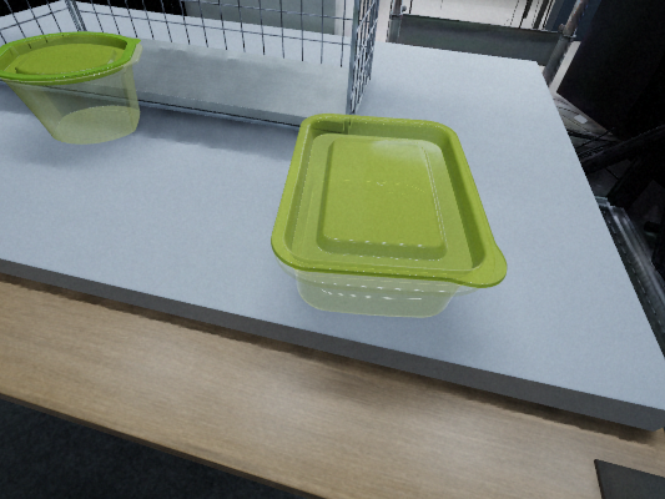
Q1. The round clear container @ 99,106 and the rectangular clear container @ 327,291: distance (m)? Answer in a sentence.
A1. The round clear container @ 99,106 and the rectangular clear container @ 327,291 are 0.252 meters apart.

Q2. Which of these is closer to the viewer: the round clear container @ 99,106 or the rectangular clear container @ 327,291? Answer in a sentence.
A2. Between the round clear container @ 99,106 and the rectangular clear container @ 327,291, the one more in the foreground is the rectangular clear container.

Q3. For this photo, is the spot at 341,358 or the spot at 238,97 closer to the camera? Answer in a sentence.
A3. Of the spot at 238,97 and the spot at 341,358, the one nearer the lens is the spot at 341,358.

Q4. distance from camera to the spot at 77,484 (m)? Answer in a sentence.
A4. The distance from the camera to the spot at 77,484 is 0.672 meters.

